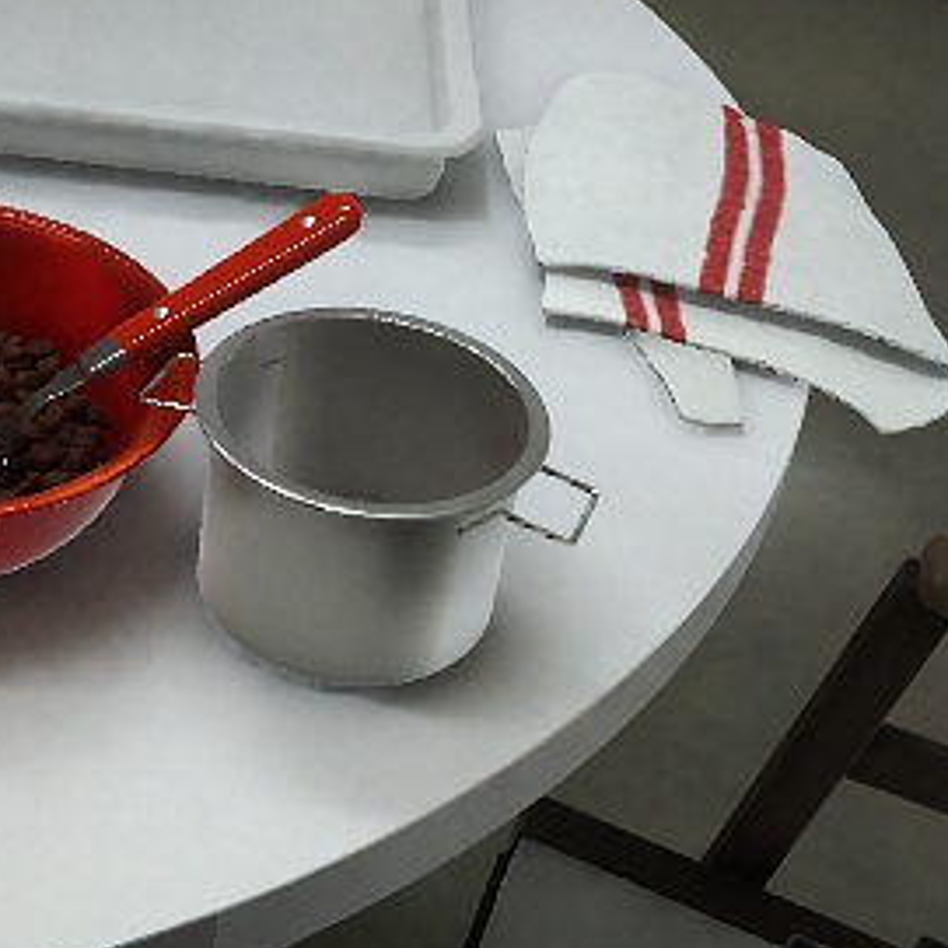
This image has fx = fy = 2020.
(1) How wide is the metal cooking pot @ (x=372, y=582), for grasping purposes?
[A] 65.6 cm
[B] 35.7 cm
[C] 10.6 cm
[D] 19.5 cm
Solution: C
